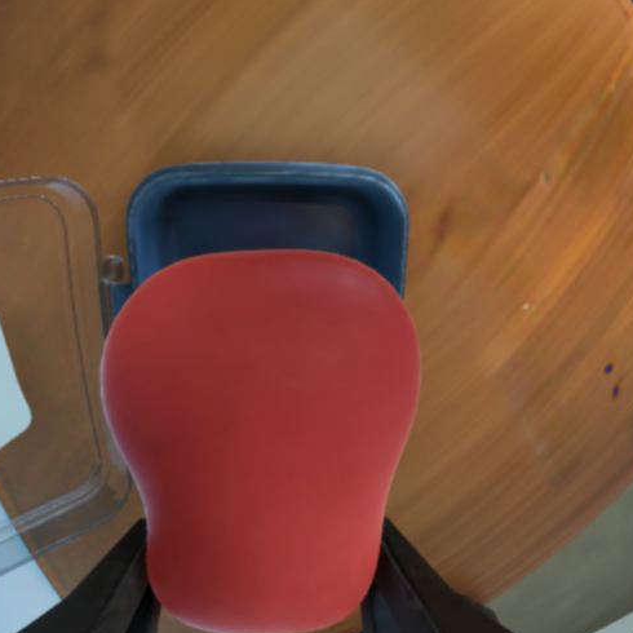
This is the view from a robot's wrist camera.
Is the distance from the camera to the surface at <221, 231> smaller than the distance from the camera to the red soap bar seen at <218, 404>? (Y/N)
N

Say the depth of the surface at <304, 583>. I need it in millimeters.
The depth is 65 millimeters.

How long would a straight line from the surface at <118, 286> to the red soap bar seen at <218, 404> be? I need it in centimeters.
8.2 centimeters

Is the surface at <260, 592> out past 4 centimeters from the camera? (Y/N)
Y

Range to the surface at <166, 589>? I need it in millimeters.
Maybe 65 millimeters.

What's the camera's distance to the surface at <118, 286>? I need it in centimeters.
11.4 centimeters from the camera.

